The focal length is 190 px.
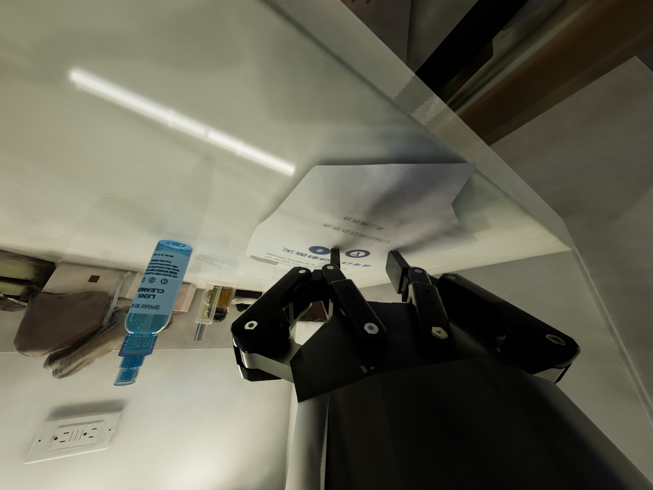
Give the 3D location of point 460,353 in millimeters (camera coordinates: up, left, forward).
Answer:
(-40, -50, 70)

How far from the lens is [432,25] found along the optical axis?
0.143 m

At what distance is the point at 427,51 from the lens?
6.16 inches

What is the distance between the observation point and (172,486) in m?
0.422

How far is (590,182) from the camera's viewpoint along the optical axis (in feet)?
0.583

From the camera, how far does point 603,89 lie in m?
0.184

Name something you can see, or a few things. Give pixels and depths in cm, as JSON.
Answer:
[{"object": "blue plastic bottle", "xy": [153, 299], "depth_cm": 17.1}, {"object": "white paper packet", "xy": [367, 234], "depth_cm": 13.4}, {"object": "grey brown bag", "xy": [67, 339], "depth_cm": 27.0}, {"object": "clear perfume bottle", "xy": [206, 314], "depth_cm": 40.2}]

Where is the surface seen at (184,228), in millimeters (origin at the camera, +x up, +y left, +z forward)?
(15, 124, 166)

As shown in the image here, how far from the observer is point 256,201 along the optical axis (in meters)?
0.122

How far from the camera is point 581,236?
0.175 metres

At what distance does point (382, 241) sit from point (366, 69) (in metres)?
0.104

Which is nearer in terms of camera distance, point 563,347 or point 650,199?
point 563,347

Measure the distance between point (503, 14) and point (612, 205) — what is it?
0.183 meters

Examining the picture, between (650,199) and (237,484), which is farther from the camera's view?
(237,484)

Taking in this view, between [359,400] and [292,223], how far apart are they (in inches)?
4.17

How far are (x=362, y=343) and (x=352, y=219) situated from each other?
0.070m

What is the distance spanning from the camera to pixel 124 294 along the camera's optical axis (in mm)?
335

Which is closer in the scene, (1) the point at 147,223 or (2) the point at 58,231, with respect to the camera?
(1) the point at 147,223
